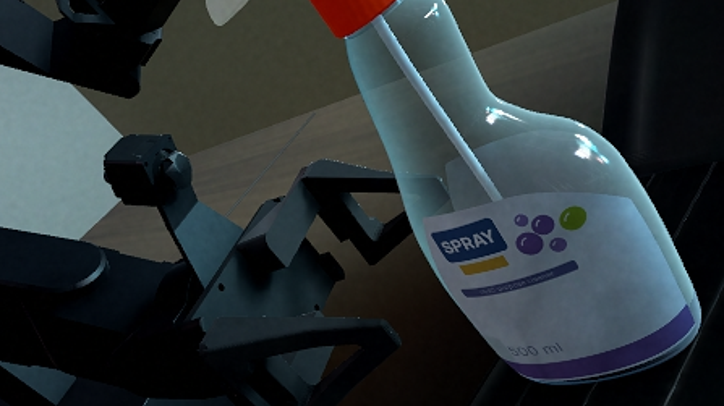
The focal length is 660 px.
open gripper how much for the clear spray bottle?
83mm, roughly.
